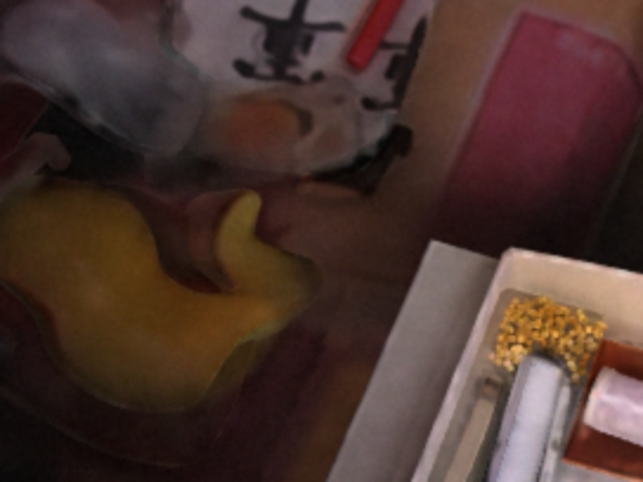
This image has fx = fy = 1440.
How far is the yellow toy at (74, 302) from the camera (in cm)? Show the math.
Real size: about 17.5 cm
Edge pixels: (25, 410), (129, 186)
Size in the image = sqrt((129 - 25)^2 + (410 - 186)^2) = 247 px
Distance = focal length * real size / size in the image = 1440 * 17.5 / 247 = 102.0 cm
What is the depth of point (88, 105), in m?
1.03
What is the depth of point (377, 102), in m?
1.08
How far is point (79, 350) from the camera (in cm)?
92.3
